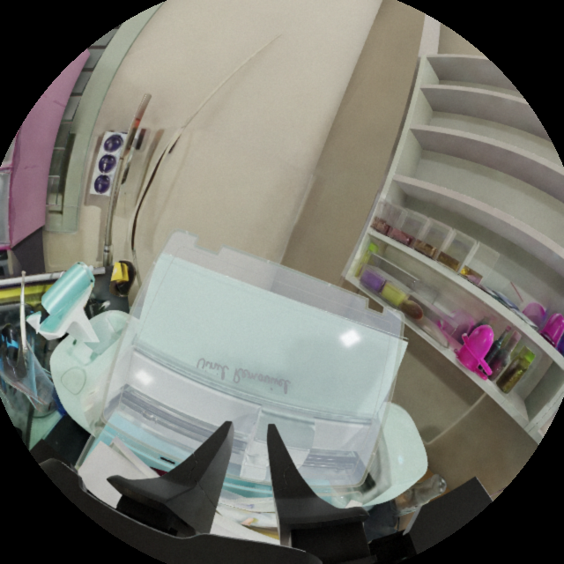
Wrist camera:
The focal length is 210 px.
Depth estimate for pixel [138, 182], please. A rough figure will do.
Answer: 35 centimeters
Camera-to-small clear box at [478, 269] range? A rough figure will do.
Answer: 24 centimeters
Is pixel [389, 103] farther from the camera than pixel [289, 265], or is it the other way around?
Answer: Pixel [289, 265]
